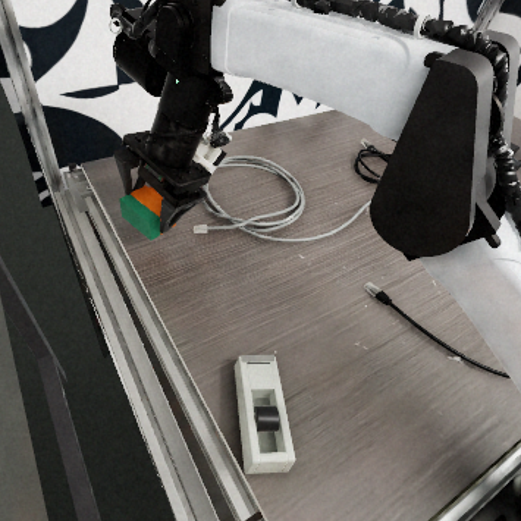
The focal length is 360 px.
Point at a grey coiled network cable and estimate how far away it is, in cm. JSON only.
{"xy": [298, 210], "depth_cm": 61.8}
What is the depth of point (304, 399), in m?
0.422
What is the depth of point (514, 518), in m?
0.343
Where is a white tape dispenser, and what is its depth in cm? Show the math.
Pixel: (264, 435)
Edge pixels: (239, 416), (285, 411)
Apparent size = sqrt((285 - 239)**2 + (416 - 411)**2) = 46 px
Physical size ~ 4.9 cm
Distance = focal length * physical size / apparent size = 360 * 4.9 / 46 = 38.3 cm
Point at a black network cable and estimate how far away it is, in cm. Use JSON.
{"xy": [385, 300], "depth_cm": 51.4}
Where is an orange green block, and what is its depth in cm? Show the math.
Pixel: (144, 225)
Edge pixels: (119, 198), (159, 232)
Apparent size = sqrt((159 - 119)**2 + (232 - 198)**2) = 52 px
Physical size ~ 7.3 cm
Distance = focal length * physical size / apparent size = 360 * 7.3 / 52 = 50.5 cm
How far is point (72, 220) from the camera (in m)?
0.666
